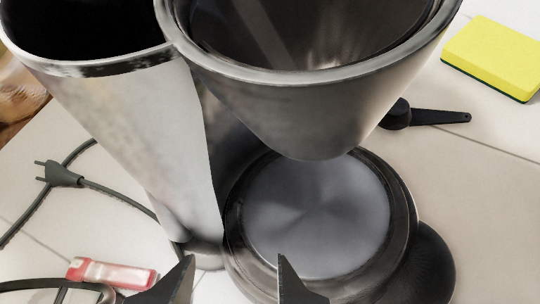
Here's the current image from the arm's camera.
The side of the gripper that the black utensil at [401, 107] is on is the right.
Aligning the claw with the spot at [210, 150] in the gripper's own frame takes 3.5 centimetres to the left and 3.3 centimetres down.
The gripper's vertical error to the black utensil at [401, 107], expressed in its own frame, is 3.5 centimetres down.
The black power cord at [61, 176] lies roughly 41.4 centimetres from the fingertips.
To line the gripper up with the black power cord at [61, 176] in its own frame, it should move 21.3 centimetres to the left and 10.8 centimetres down.
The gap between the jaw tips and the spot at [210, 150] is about 21.6 centimetres.
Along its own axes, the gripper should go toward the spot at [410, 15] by 8.5 centimetres to the right and 7.2 centimetres up.
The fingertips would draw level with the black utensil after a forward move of 35.3 centimetres.
